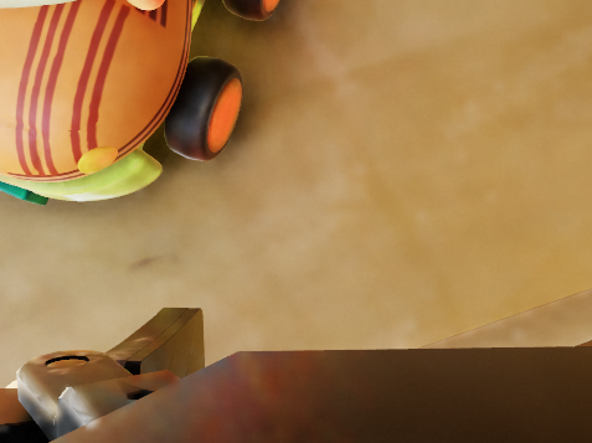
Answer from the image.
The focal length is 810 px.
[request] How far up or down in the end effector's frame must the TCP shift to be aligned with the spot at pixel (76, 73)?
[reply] Up 5.5 centimeters.
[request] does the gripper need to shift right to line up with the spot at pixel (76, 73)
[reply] Nope.
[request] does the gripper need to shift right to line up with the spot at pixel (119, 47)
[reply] Nope.
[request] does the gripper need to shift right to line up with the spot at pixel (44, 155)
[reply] Nope.
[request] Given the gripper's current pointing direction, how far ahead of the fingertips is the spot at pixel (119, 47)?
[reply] 3.5 centimeters.
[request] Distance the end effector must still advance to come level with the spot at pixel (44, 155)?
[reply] 3.9 centimeters.
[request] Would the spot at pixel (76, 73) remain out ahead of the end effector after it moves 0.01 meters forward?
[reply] Yep.
